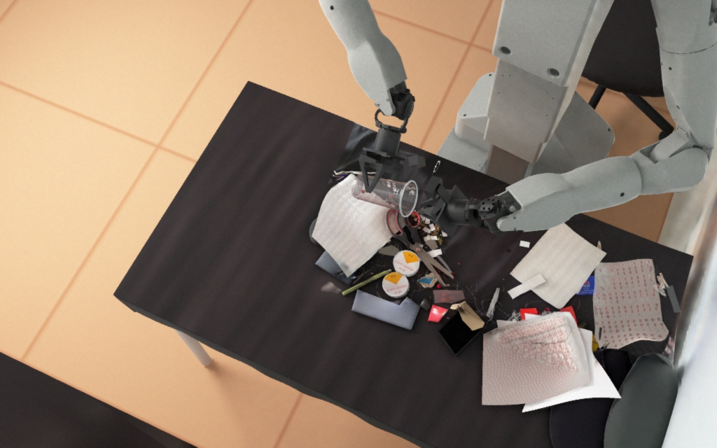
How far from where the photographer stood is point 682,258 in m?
1.948

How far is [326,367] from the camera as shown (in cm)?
185.7

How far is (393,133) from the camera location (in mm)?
1881

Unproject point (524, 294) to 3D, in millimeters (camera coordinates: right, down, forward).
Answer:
(400, 170, 1920)

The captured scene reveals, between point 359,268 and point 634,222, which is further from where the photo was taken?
point 634,222

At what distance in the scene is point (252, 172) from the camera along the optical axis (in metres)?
2.078

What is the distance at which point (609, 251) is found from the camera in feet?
6.431

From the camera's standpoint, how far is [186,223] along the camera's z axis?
79.57 inches

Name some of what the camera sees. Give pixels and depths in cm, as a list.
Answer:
- off-white patterned sheet (362,230): 197.9 cm
- black box (461,332): 186.4 cm
- white strip (524,288): 191.9 cm

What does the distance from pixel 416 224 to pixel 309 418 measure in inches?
34.46

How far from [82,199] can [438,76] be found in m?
1.411

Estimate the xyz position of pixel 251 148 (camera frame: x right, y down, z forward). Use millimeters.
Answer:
(-283, -200, 2108)

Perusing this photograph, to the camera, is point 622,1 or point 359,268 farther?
point 622,1

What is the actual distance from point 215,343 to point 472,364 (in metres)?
0.611

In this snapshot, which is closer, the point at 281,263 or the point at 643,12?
the point at 281,263

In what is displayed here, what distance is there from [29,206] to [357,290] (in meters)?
1.546

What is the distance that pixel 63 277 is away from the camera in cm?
276.6

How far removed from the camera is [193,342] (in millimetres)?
2391
